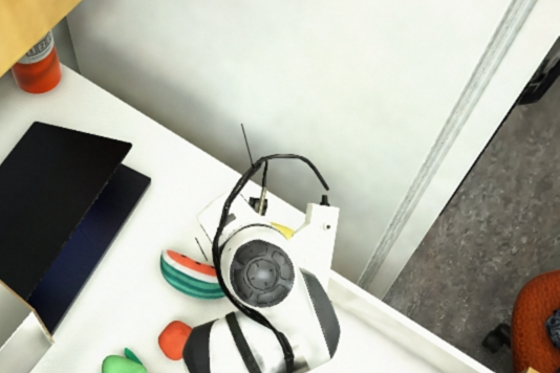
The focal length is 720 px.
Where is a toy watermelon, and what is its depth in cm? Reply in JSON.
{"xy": [199, 273], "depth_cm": 107.7}
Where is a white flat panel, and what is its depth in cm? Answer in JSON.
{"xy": [466, 145], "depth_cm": 94.3}
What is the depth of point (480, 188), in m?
2.235
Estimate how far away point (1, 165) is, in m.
1.186
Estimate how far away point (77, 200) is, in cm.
107.8
